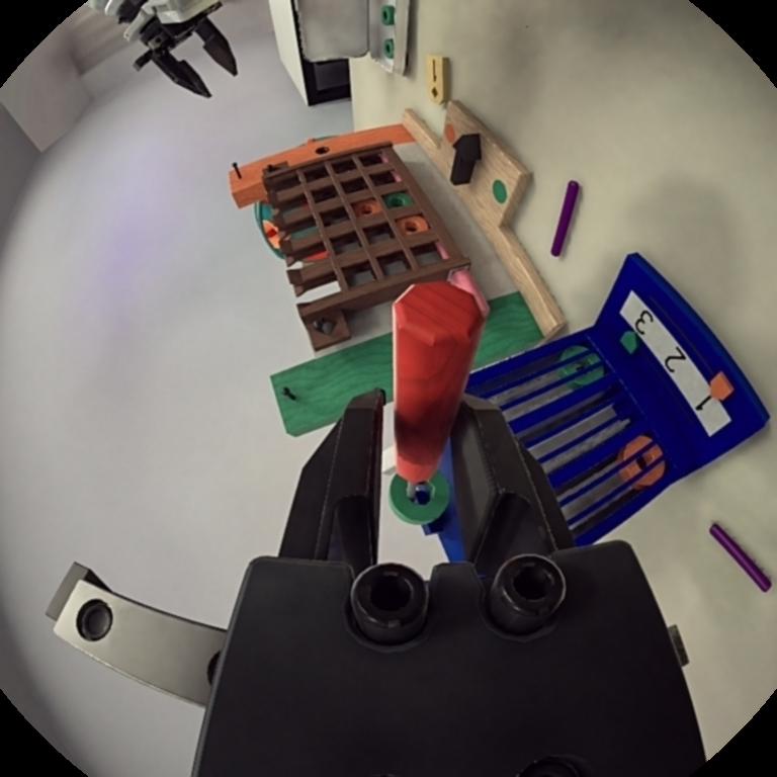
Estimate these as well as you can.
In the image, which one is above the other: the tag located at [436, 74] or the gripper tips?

The tag located at [436, 74]

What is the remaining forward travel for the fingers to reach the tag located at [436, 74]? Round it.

0.27 meters

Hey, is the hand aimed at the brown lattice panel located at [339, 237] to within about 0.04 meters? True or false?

False

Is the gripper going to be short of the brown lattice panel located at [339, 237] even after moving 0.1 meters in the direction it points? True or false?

True

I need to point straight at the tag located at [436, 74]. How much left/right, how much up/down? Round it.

0.03 meters right, 0.21 meters up

